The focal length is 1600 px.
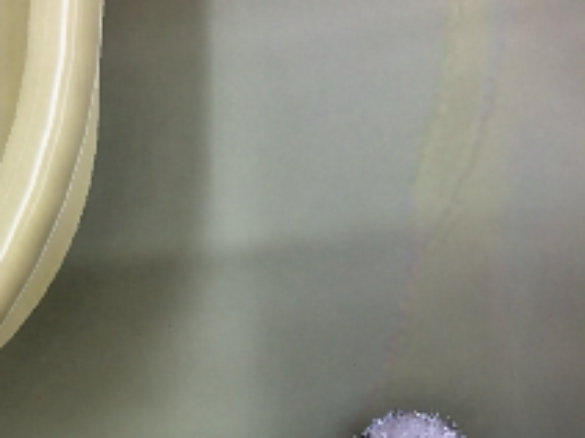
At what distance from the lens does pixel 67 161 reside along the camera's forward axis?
142 mm

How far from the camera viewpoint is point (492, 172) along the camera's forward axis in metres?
0.205

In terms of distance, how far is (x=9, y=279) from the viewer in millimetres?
141

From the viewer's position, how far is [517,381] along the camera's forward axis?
20.2cm

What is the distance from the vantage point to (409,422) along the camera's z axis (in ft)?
0.634

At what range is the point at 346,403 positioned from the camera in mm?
203

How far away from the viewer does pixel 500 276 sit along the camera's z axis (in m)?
0.204

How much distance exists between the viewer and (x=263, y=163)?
0.208 meters

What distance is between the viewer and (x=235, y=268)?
206 mm
